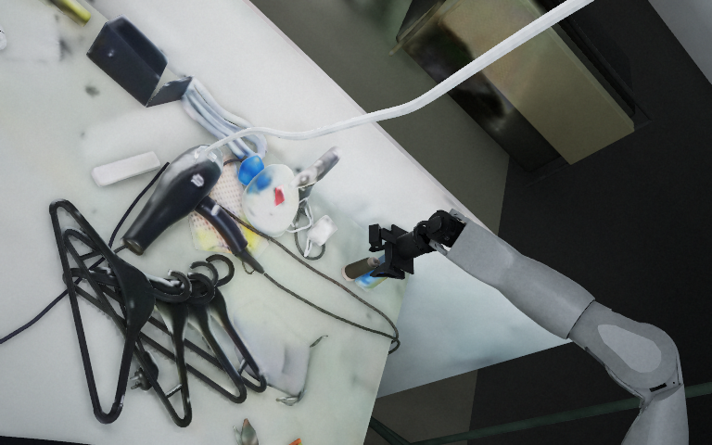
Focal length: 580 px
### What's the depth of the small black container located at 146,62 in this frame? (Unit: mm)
1181 millimeters

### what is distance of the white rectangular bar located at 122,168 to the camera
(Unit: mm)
1114 millimeters

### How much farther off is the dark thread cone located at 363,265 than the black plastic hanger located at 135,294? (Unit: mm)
340 millimeters

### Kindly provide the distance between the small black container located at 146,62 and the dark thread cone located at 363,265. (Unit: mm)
640 millimeters

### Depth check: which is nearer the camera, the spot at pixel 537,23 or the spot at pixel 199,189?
the spot at pixel 537,23

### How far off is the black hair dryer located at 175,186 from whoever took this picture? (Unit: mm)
1120 millimeters

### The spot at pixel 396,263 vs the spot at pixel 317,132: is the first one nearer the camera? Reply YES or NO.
NO

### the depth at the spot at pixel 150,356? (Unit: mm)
1005 millimeters

